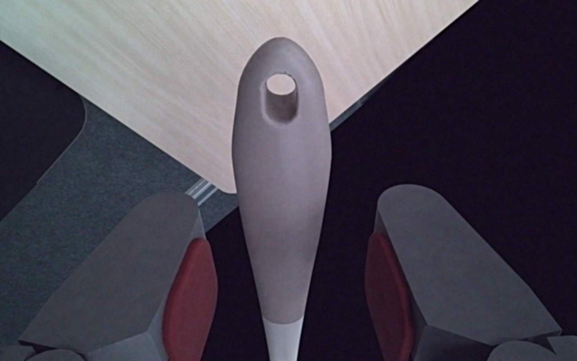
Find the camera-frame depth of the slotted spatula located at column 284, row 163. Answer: 11.2 cm
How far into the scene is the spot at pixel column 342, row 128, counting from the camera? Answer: 156.0 cm
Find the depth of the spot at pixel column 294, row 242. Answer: 13.6 cm
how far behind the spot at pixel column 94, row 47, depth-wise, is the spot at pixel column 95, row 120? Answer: 79.7 cm
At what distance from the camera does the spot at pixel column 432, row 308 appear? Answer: 9.5 cm
